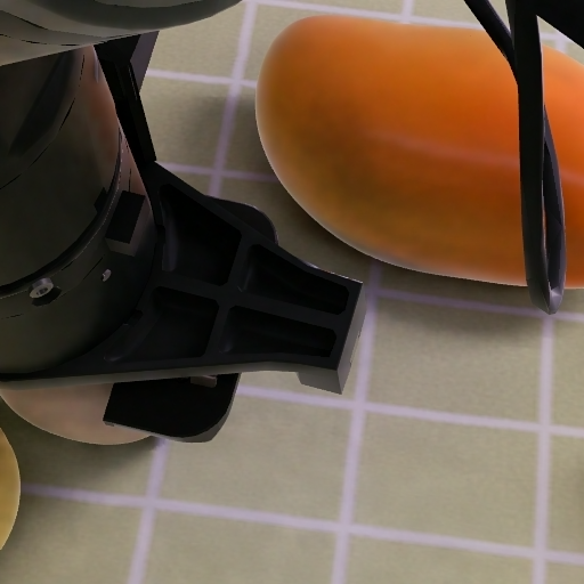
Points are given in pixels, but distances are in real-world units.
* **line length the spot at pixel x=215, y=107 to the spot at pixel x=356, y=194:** 3.1 inches
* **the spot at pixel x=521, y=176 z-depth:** 11.8 inches
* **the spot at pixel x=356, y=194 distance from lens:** 20.8 inches
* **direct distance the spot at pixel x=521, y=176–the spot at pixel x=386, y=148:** 8.8 inches
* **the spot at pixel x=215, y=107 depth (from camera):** 23.2 inches
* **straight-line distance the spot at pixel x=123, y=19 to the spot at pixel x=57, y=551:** 11.3 inches
